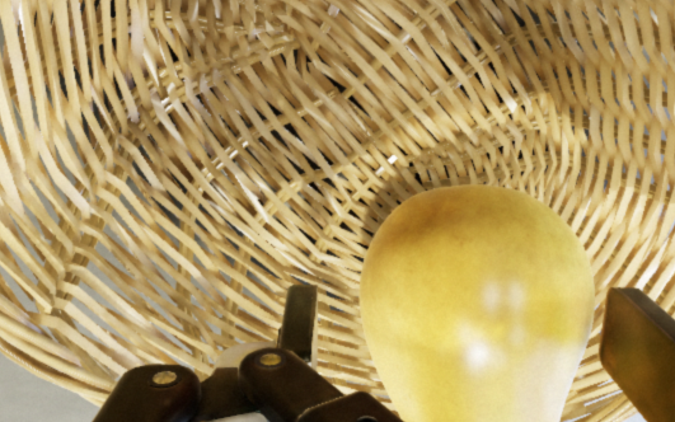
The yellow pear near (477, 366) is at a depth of 6 in.
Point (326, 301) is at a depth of 8 in.
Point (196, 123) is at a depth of 7 in.
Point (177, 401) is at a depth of 4 in.
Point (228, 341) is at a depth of 7 in.
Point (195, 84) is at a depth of 6 in.
